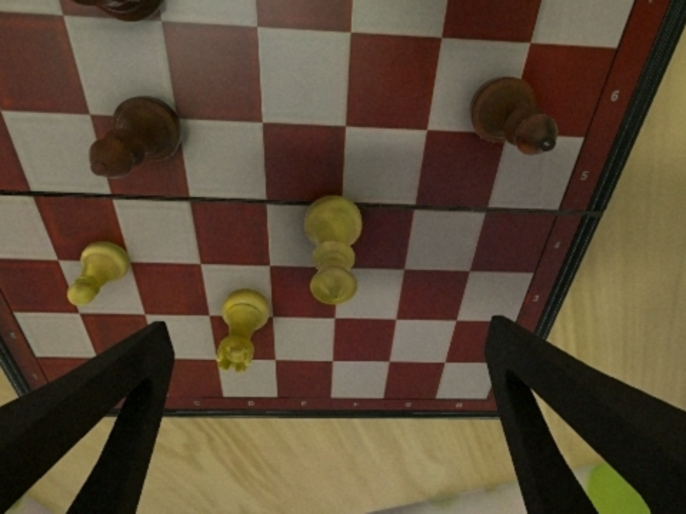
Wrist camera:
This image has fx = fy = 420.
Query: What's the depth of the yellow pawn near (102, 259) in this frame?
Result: Approximately 0.199 m.
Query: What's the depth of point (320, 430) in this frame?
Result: Approximately 0.338 m.
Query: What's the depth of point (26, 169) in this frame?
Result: Approximately 0.185 m.
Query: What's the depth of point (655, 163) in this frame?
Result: Approximately 0.219 m.
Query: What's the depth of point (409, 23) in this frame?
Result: Approximately 0.158 m.
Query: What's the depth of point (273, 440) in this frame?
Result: Approximately 0.344 m.
